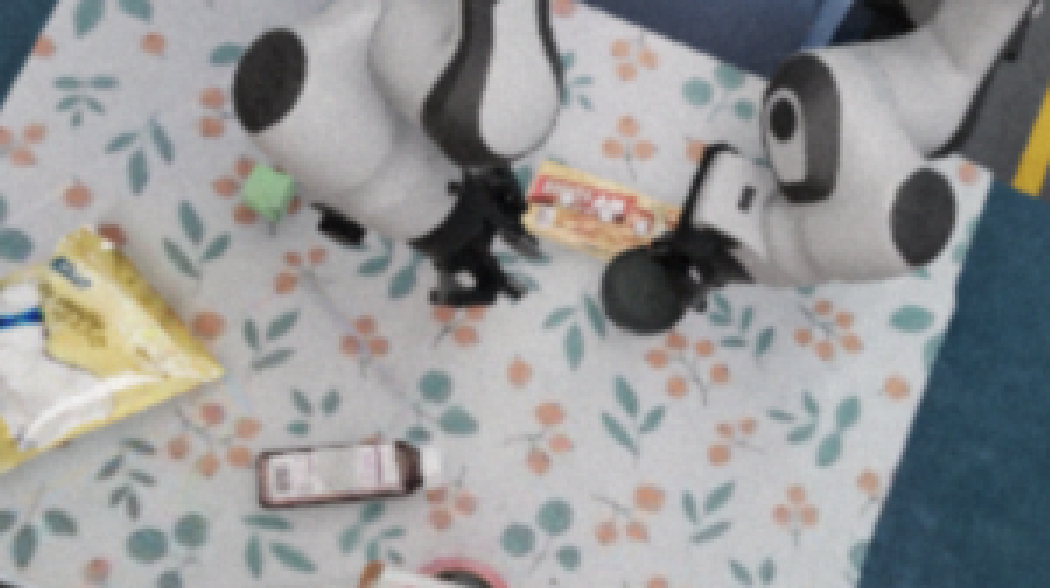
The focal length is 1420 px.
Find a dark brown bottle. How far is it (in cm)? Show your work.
Position in the image: (302, 477)
Edges: (259, 482), (423, 467)
Size in the image = √((423 - 259)² + (482 - 467)²) = 165 px
Actual size ≈ 14.2 cm
Distance from the camera = focal length × actual size / size in the image = 1420 × 14.2 / 165 = 122.2 cm
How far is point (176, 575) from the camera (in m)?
1.264
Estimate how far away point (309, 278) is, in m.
1.337
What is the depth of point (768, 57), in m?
1.613
